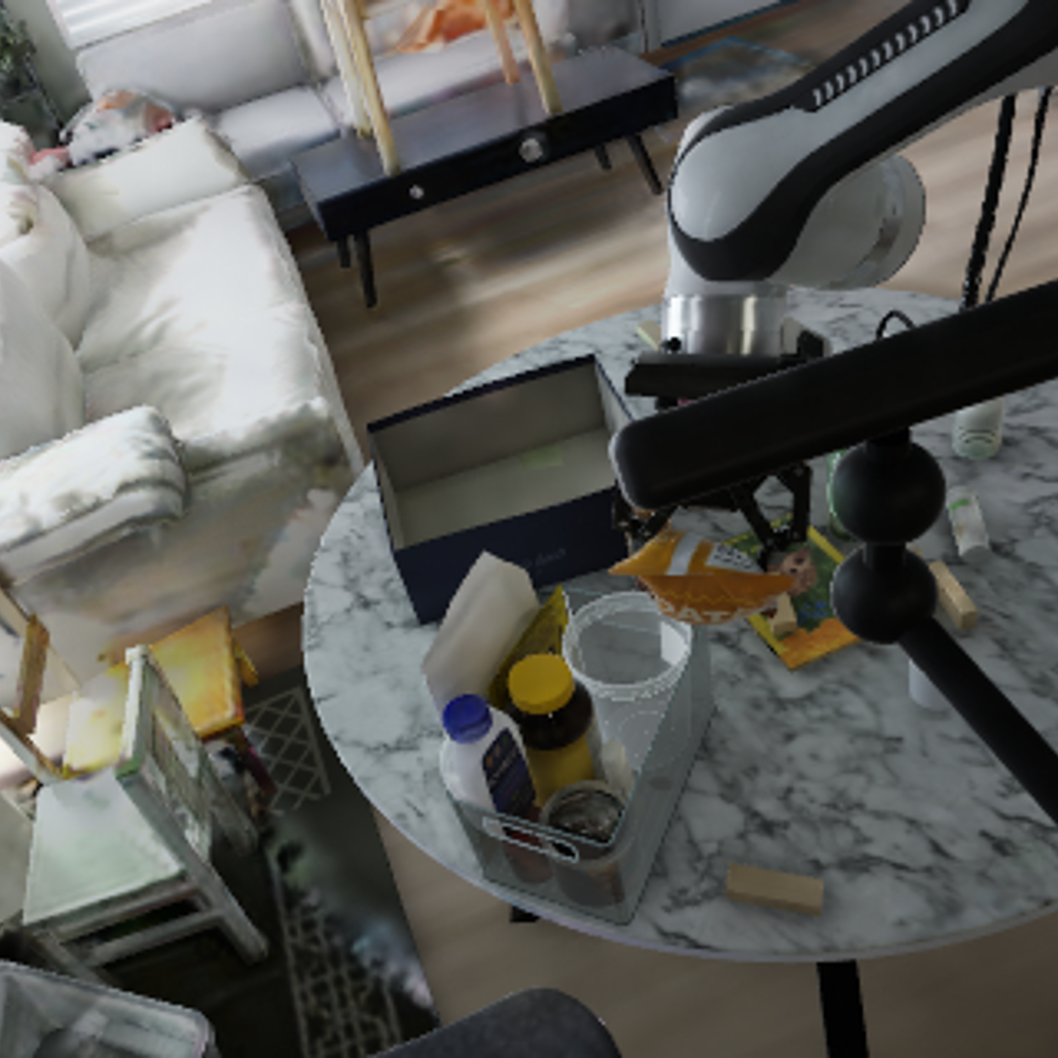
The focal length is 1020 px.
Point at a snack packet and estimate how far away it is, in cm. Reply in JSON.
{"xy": [705, 583], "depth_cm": 72.9}
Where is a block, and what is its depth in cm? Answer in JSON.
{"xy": [758, 891], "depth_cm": 82.6}
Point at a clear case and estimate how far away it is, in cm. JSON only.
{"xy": [656, 798], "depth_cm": 85.8}
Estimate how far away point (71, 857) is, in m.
1.642
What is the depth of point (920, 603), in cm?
36.5
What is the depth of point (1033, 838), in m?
0.822
